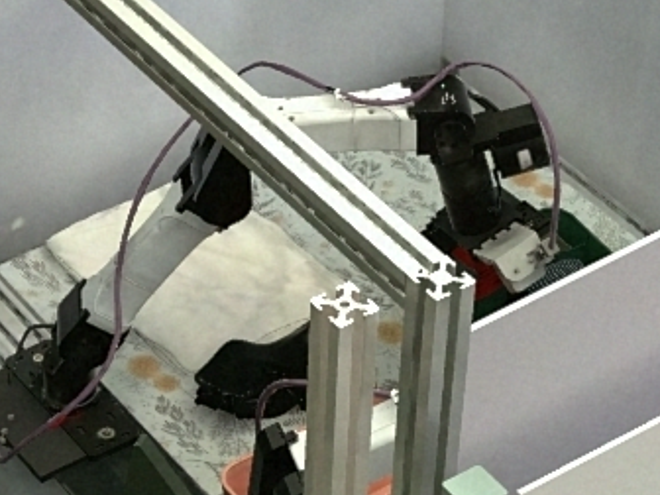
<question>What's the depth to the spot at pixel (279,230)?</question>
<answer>About 9.8 feet</answer>
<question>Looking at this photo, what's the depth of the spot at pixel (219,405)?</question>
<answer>About 9.0 feet</answer>
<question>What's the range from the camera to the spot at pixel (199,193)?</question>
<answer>About 8.3 feet</answer>
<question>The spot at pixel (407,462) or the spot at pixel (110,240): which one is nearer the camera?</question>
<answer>The spot at pixel (407,462)</answer>
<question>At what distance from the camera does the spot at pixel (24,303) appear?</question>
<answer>About 9.5 feet</answer>
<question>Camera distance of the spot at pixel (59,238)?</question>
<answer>About 9.7 feet</answer>
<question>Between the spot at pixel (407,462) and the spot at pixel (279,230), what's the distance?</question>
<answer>About 4.9 feet</answer>
